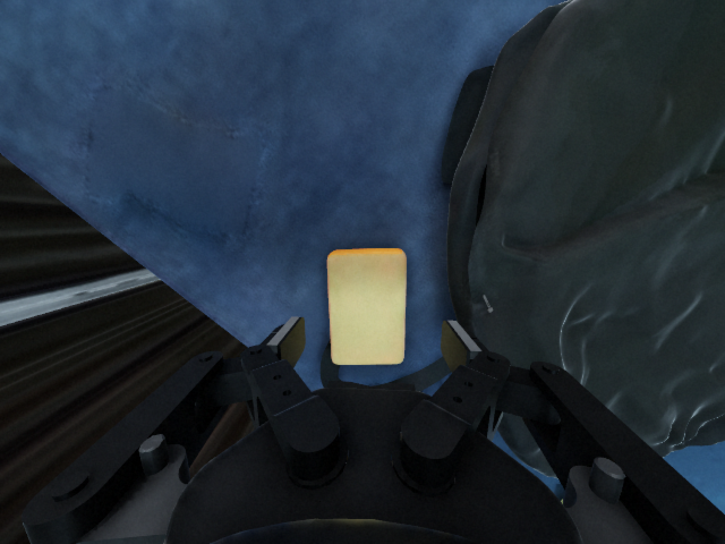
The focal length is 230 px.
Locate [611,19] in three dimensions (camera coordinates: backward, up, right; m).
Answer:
(-0.130, 0.143, 0.141)

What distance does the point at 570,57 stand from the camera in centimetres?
13.2

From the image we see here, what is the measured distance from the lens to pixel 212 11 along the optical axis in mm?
181

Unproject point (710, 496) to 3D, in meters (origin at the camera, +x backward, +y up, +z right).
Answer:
(-0.286, -0.280, 0.434)

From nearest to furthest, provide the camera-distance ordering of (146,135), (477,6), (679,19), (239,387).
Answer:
1. (239,387)
2. (679,19)
3. (477,6)
4. (146,135)

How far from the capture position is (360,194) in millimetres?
210

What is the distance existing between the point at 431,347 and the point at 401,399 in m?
0.183

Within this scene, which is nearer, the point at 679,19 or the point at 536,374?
the point at 536,374

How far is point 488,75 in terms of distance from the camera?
18.6cm

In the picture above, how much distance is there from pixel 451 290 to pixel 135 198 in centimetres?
29.6

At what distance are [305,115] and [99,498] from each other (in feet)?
0.769

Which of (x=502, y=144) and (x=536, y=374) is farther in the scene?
(x=502, y=144)

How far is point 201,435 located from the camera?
81 millimetres

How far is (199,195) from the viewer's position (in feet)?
0.691

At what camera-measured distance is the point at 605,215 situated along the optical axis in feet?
0.537

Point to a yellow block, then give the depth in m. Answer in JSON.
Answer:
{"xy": [383, 279], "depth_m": 0.199}

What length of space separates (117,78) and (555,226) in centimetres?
36.2

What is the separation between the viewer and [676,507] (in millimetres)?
45
